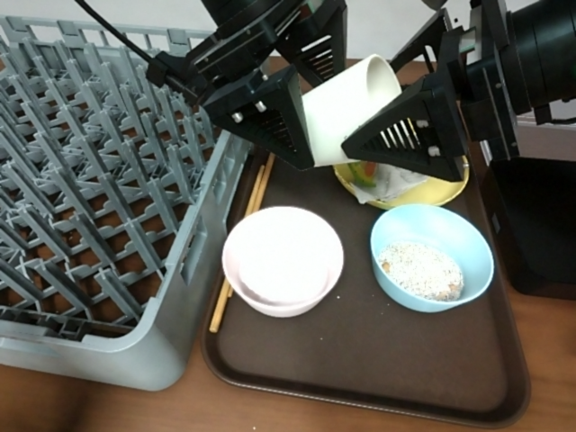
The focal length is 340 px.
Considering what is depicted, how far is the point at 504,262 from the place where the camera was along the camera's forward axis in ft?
1.287

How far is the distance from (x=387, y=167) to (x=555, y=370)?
28.4 centimetres

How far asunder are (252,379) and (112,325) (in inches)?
5.71

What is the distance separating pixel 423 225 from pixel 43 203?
448mm

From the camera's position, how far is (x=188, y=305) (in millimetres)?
315

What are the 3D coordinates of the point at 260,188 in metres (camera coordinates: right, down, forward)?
(-0.036, -0.036, 0.453)

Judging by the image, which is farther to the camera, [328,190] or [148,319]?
[328,190]

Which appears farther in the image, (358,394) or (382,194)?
(382,194)

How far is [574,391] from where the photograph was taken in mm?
313

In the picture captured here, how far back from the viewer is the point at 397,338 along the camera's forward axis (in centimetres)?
33.8

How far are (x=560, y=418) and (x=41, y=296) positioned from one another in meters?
0.501

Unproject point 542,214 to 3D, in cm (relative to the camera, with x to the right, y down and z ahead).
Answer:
(32.5, -0.2, 43.9)

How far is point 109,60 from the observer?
0.596 metres

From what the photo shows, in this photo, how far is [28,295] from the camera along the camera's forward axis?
13.17 inches

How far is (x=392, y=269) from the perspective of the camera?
0.371 m

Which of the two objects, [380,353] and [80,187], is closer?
[380,353]

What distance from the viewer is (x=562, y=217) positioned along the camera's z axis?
43.7 centimetres

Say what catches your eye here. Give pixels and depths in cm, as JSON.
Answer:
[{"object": "light blue bowl", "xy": [465, 238], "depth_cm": 37.3}, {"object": "grey dishwasher rack", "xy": [74, 354], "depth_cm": 25.4}, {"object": "pale pink bowl", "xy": [284, 262], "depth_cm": 38.8}]
